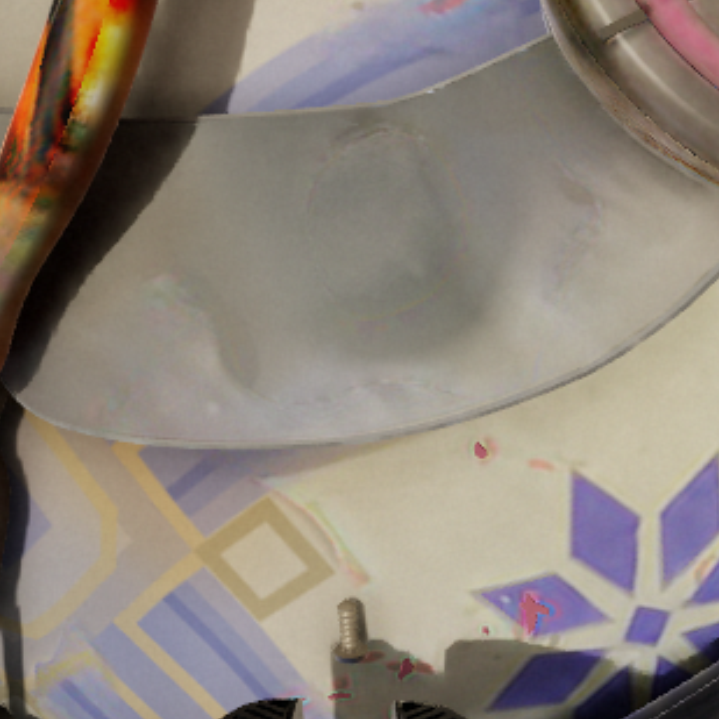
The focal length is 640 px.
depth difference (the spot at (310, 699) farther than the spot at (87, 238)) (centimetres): 3.0
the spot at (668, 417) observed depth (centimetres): 13.0
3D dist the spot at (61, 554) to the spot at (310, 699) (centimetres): 7.3
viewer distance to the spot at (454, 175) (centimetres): 11.1
